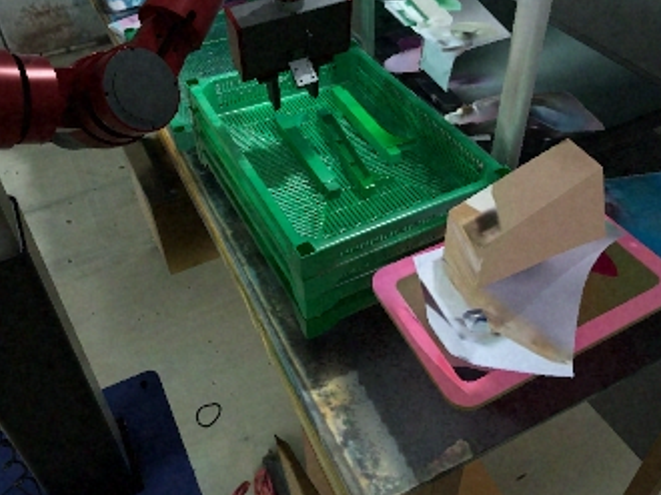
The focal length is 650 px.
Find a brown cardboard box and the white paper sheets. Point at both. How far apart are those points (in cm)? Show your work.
Brown cardboard box: pixel (555, 185), depth ≈ 70.3 cm
White paper sheets: pixel (529, 339), depth ≈ 65.7 cm
Difference in the image plane ≈ 16.1 cm
Depth difference = 70.3 − 65.7 = 4.6 cm
Straight-line distance = √(difference in the image plane² + depth difference²) = √(16.1² + 4.6²) = 16.7 cm
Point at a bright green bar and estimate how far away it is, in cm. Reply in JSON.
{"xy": [365, 127], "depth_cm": 95.7}
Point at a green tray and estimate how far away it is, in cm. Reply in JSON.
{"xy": [321, 249], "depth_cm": 71.8}
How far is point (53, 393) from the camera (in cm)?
118.5
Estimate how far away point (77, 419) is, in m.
1.257
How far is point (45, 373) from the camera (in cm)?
114.7
